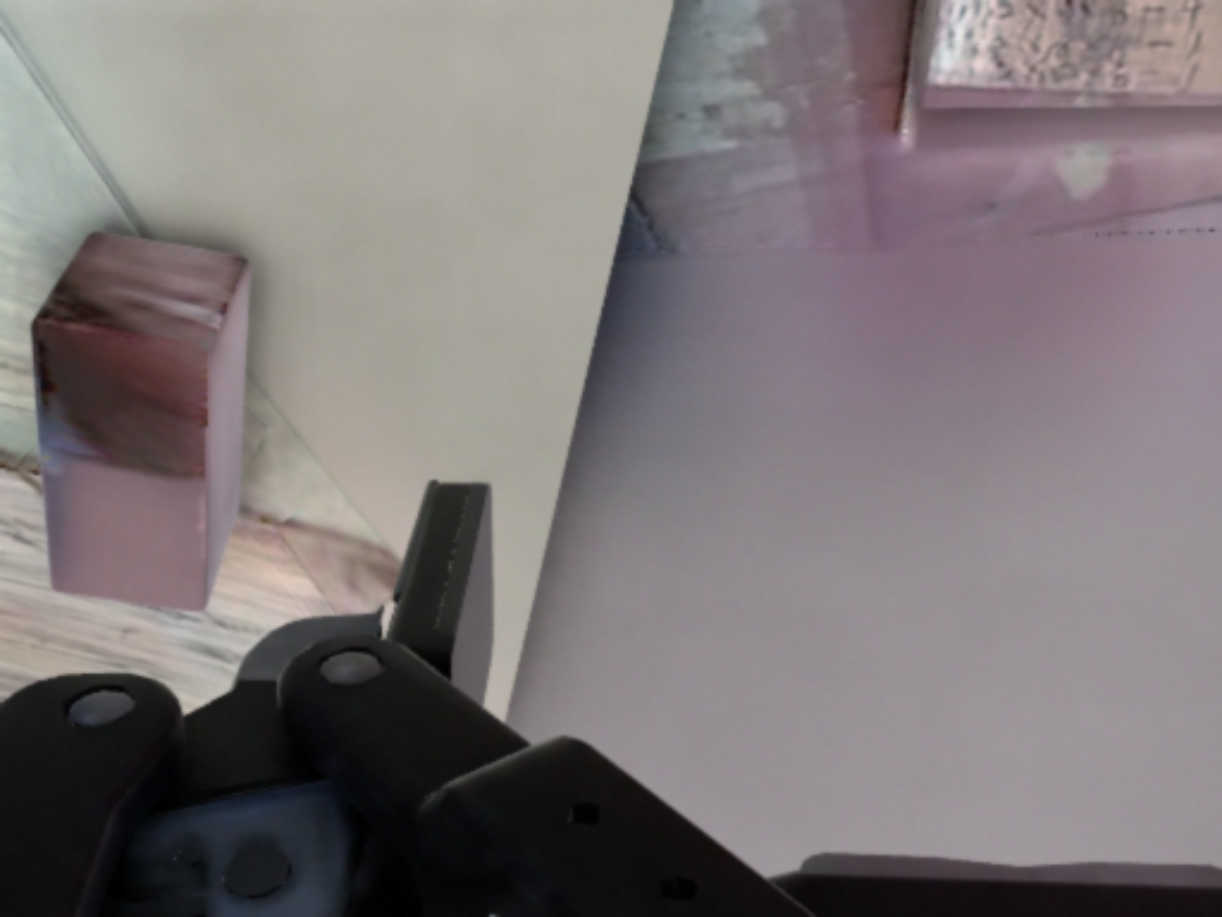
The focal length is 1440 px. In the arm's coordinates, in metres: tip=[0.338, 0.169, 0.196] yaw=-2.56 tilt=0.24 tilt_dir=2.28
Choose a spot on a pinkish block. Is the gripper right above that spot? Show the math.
Pinkish block: at (170, 509)
Spot straight below the gripper: above the image
Error right in the image: about -0.151 m
Error up in the image: about -0.145 m
Image right, in the arm's axes = (cos(yaw), sin(yaw)) = (cos(-2.56), sin(-2.56)) = (-0.836, -0.549)
Image up, in the arm's axes = (-sin(yaw), cos(yaw)) = (0.549, -0.836)
Move = error right * image right + error up * image up = -0.151 * (-0.836, -0.549) + (-0.145) * (0.549, -0.836) = (0.047, 0.204) m
New position = tip + move = (0.338, 0.169) + (0.047, 0.204) = (0.385, 0.373) m
Distance to move = sqrt(0.047^2 + 0.204^2) = 0.209 m
Lined up (within 0.02 m)? 0.209 >= 0.02, so no
